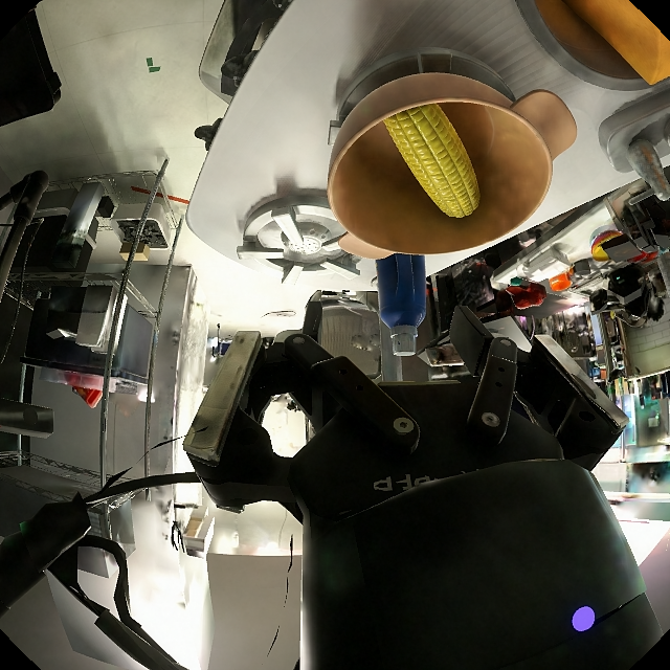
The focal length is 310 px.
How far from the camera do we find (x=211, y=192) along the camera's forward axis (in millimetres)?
234

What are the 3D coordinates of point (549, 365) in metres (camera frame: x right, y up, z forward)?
(0.089, -0.013, 0.106)

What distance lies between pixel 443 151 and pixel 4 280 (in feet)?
1.314

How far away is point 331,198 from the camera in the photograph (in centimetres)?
14.2

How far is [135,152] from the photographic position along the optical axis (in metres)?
1.031

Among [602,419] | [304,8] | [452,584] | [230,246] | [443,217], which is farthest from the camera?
[230,246]

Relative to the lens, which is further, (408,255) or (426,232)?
(408,255)

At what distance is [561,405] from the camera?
9.7 cm

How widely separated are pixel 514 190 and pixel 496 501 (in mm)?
182

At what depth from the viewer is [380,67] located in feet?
0.403

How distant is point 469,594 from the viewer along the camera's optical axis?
27 mm

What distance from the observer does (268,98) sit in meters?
0.152

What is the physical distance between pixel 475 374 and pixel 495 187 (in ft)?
0.401

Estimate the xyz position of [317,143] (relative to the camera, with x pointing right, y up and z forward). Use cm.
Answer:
(-1.3, 13.8, 19.2)

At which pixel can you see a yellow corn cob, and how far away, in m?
(421,129), 0.111 m

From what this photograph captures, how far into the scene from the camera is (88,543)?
7.2cm

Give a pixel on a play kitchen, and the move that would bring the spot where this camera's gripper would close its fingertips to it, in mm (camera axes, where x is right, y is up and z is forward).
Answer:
(289, 208), offset (-67, 91, 67)

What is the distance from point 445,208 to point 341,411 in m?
0.143

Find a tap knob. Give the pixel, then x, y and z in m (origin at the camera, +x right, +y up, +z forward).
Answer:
(638, 166), at (0.223, 0.123, 0.121)

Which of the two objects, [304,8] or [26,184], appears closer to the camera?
[304,8]
